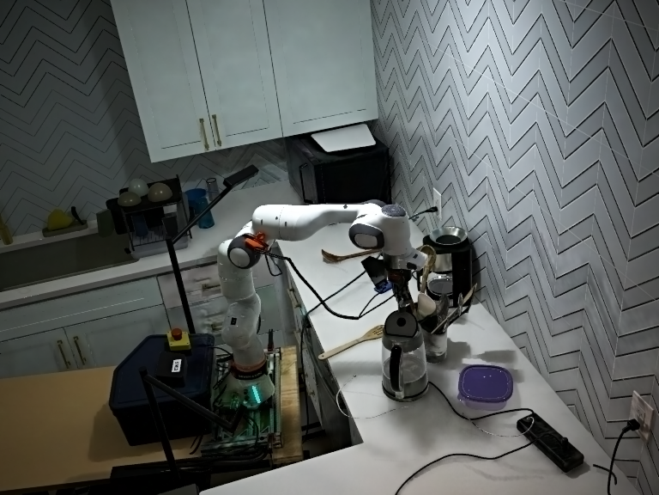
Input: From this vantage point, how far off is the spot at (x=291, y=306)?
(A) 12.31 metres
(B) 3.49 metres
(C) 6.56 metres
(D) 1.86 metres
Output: (B) 3.49 metres
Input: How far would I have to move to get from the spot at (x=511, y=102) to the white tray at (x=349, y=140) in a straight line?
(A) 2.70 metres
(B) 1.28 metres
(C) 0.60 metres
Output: (B) 1.28 metres
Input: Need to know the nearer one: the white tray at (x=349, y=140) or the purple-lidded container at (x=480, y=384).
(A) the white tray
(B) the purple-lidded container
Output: (B) the purple-lidded container
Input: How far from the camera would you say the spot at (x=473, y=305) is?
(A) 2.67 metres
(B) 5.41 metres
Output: (A) 2.67 metres
